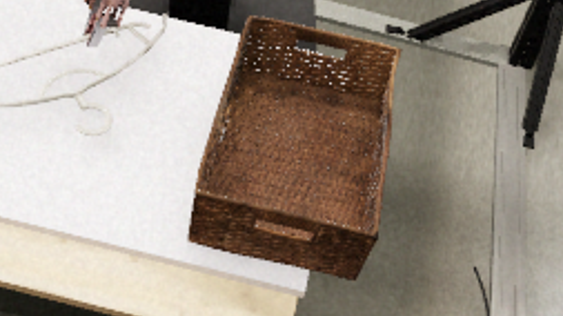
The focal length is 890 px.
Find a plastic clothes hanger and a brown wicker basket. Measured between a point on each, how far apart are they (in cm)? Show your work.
Plastic clothes hanger: pixel (81, 99), depth: about 140.4 cm
Brown wicker basket: pixel (328, 150), depth: about 144.3 cm
Offset across the image: about 40.1 cm
Depth offset = 144.3 - 140.4 = 3.9 cm
Total distance = sqrt(offset across the image^2 + depth offset^2) = sqrt(40.1^2 + 3.9^2) = 40.3 cm
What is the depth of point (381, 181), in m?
1.266
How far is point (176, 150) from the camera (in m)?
1.417
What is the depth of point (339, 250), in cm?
125.0
